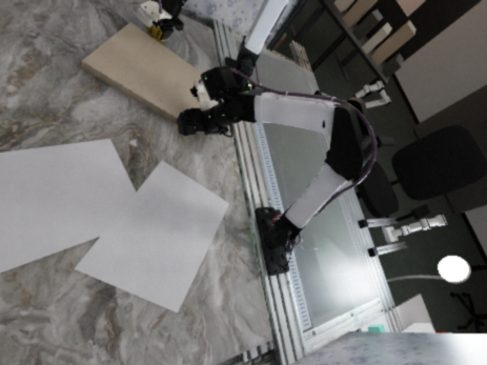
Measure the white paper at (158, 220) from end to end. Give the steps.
Actual size ≈ 29.5 cm
Edge pixels: (126, 291), (181, 173)
Size in pixels = √((181 - 126)² + (291 - 173)²) = 130 px
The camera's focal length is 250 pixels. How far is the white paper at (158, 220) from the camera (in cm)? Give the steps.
Distance = focal length · actual size / size in pixels = 250 · 29.5 / 130 = 56.7 cm
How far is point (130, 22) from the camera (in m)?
0.750
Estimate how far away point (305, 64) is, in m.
1.373
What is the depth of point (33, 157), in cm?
47.6
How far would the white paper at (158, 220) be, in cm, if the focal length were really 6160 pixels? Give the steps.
Distance = focal length · actual size / size in pixels = 6160 · 29.5 / 130 = 1397.8 cm
